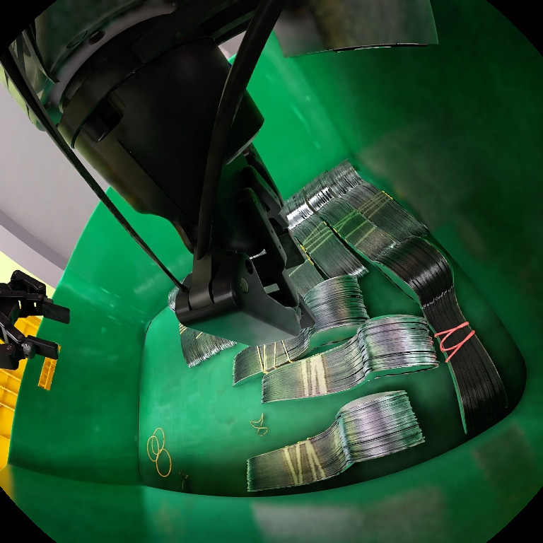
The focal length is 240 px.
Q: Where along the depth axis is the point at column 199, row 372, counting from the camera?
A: 331 mm
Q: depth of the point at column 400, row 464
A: 126 mm
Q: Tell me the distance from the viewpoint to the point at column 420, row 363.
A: 135 mm
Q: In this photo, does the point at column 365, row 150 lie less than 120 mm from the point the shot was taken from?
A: No
